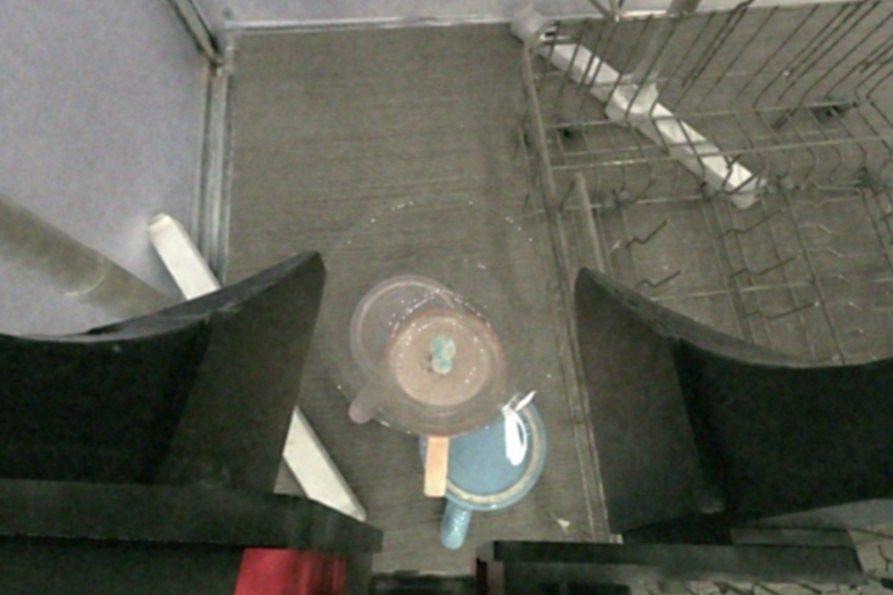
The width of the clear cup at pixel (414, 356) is 3.2in.
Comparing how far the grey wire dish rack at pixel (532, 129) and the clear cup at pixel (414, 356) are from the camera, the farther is the grey wire dish rack.
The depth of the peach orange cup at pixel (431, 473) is 11.7in.
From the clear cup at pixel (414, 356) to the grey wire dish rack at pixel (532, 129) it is 9.9in.
